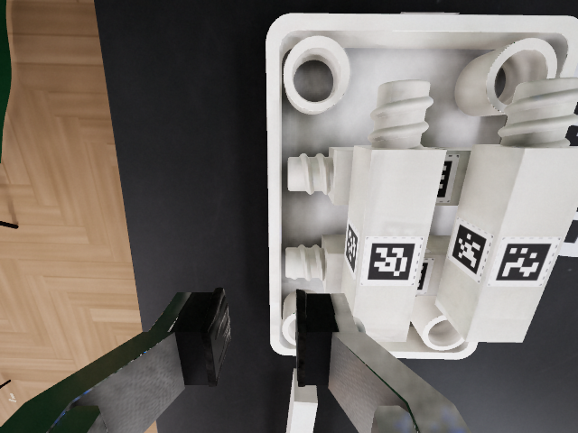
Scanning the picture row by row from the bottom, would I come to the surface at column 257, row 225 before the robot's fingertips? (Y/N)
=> N
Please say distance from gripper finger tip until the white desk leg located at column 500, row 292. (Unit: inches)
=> About 4.7 in
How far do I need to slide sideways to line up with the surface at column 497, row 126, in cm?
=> Right 13.5 cm
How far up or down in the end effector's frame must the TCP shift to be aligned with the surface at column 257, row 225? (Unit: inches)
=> Down 0.5 in
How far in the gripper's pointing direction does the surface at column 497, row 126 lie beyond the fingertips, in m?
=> About 0.095 m
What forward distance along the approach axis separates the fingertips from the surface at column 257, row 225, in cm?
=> About 10.5 cm
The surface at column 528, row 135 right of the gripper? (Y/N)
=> Y
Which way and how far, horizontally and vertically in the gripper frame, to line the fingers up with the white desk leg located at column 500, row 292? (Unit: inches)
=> Right 4.4 in, down 0.8 in
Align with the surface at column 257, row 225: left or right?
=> Left
